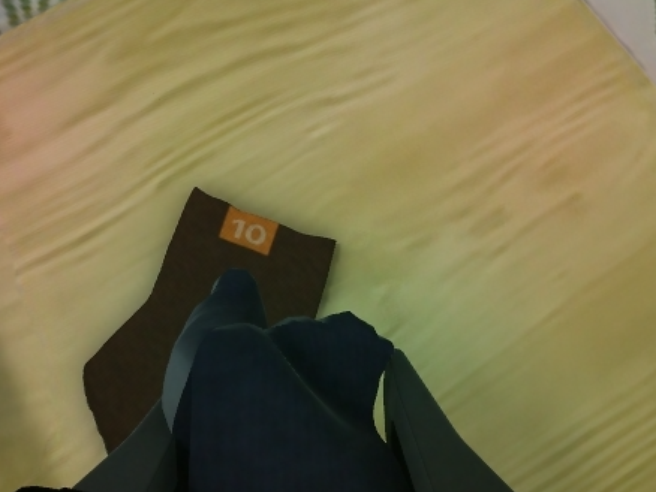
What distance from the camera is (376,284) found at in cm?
29.7

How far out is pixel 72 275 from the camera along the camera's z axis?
11.83 inches

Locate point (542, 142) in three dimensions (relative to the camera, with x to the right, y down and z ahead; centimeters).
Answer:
(11.4, -5.5, 31.6)

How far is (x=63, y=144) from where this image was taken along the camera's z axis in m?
0.320

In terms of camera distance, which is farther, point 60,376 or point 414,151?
point 414,151

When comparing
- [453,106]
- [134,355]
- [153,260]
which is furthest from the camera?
[453,106]

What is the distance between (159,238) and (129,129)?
0.066m

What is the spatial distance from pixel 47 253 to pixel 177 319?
82 millimetres

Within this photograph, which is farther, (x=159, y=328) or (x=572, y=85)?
(x=572, y=85)

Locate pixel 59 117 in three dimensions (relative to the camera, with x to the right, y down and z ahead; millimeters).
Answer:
(-149, -71, 324)

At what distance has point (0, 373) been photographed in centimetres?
28.8

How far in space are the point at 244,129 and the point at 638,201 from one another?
210 mm

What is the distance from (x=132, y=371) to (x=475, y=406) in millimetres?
162

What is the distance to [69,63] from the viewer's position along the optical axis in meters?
0.333

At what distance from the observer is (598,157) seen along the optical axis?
313 mm

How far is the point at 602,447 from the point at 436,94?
7.69 inches

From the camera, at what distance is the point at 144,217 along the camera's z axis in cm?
30.8

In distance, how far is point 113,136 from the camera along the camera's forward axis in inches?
12.62

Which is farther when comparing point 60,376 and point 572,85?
point 572,85

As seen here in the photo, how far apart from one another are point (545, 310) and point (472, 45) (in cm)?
15.2

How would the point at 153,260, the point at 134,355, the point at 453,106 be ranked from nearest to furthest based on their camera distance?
the point at 134,355
the point at 153,260
the point at 453,106

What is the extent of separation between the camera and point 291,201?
1.015ft

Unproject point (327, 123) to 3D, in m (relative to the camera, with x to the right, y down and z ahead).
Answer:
(0.000, -0.067, 0.321)
